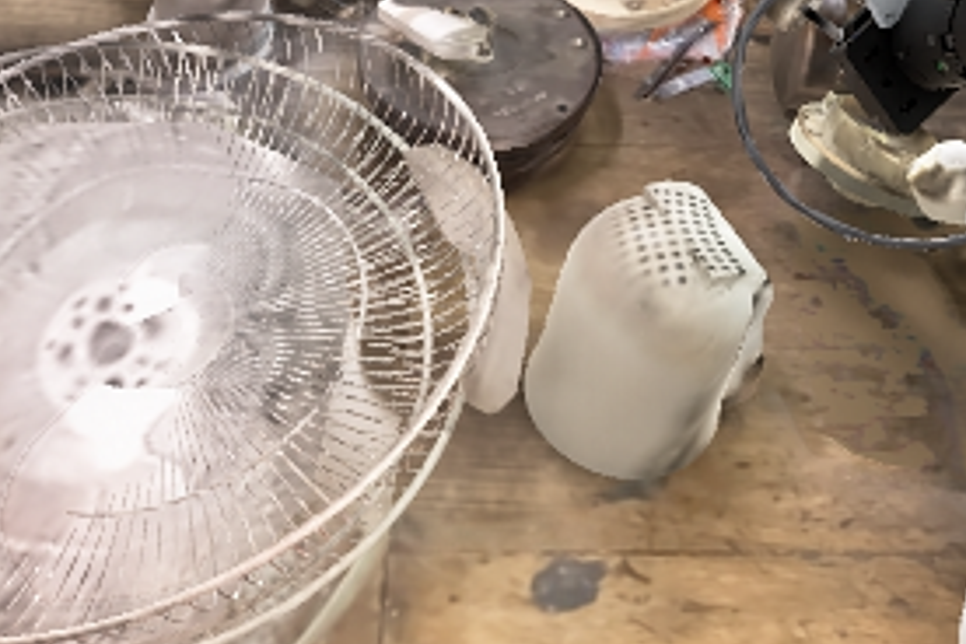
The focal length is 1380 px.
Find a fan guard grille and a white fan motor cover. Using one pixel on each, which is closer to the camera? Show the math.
Fan guard grille: at (204, 306), depth ≈ 83.1 cm
White fan motor cover: at (666, 302), depth ≈ 73.5 cm
Comparison: 73.5 < 83.1
Closer to the camera: white fan motor cover
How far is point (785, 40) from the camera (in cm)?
103.8
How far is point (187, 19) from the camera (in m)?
0.936
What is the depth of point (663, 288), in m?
0.735
